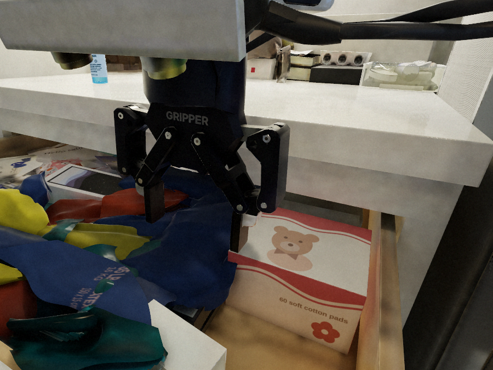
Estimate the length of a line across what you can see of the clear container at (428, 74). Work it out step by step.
Real size ≈ 4.6 cm
Edges: (402, 90), (403, 65)
Apparent size = √((403 − 402)² + (90 − 65)²) = 25 px
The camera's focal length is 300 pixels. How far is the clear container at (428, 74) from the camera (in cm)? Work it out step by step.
Distance = focal length × real size / apparent size = 300 × 4.6 / 25 = 55.2 cm
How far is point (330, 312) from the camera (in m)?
0.27
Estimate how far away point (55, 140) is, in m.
0.56
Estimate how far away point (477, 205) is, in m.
0.31
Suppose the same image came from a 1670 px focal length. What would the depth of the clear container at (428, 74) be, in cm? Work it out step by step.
Distance = focal length × real size / apparent size = 1670 × 4.6 / 25 = 307.3 cm
